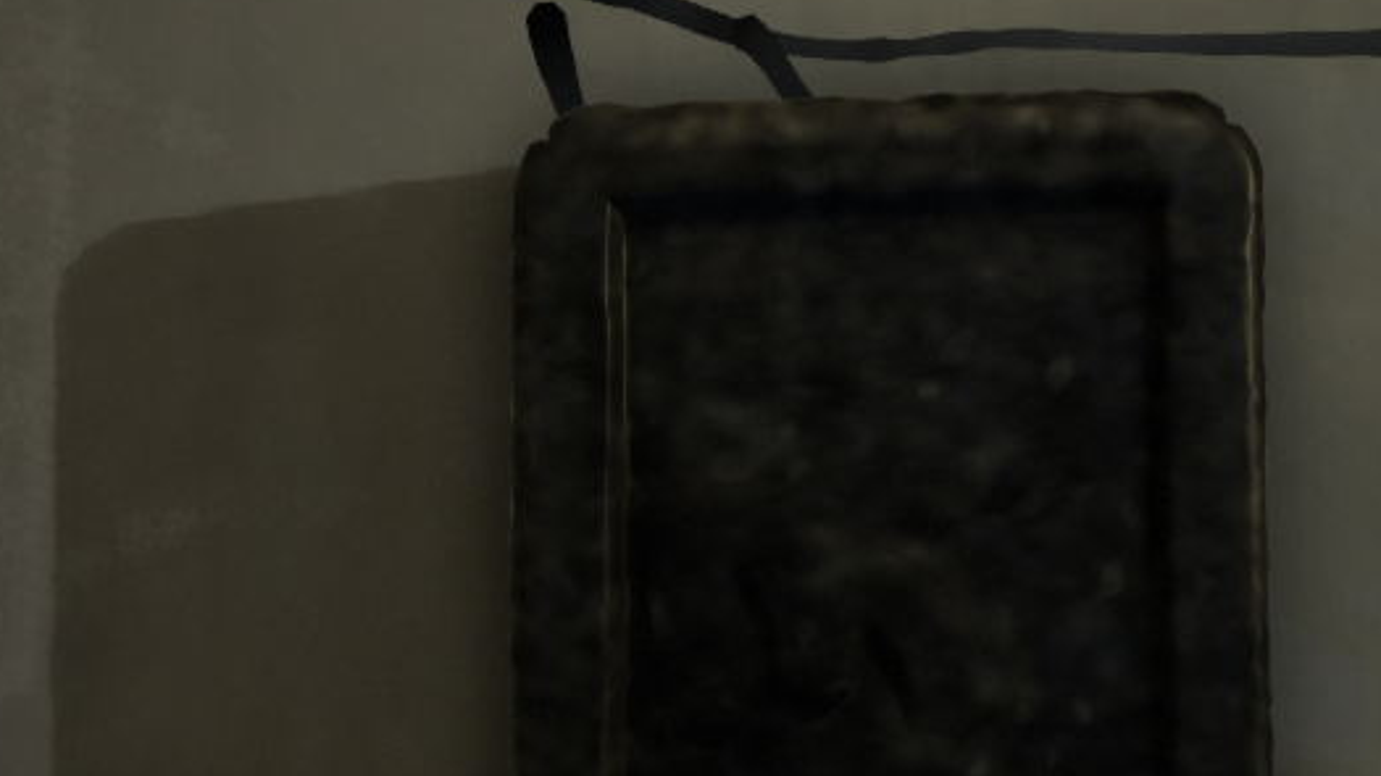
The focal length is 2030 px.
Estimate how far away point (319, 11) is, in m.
0.162
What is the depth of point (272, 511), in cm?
16.1
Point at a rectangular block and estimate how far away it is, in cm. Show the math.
Location: (1035, 401)
Opposite edges: (510, 603), (1269, 603)
Span in the image = 1269 - 510 = 759 px
True span ≈ 5.0 cm
Depth = focal length × true span / span in the image = 2030 × 5.0 / 759 = 13.4 cm
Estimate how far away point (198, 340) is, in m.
0.162
